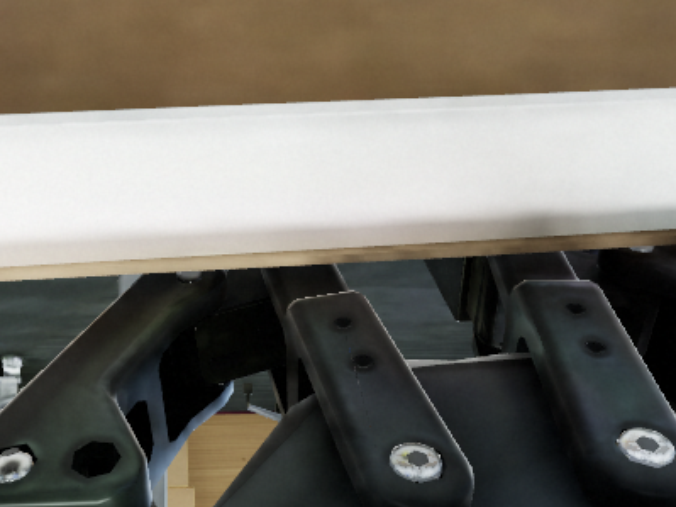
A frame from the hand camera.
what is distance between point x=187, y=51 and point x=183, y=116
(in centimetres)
6.8 cm
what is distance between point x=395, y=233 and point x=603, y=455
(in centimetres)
4.7 cm
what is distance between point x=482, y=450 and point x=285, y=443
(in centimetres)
2.4 cm
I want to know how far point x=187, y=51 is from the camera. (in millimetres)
149 mm
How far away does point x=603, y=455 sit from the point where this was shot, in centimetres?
8.1 cm
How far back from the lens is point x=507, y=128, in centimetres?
9.8 cm
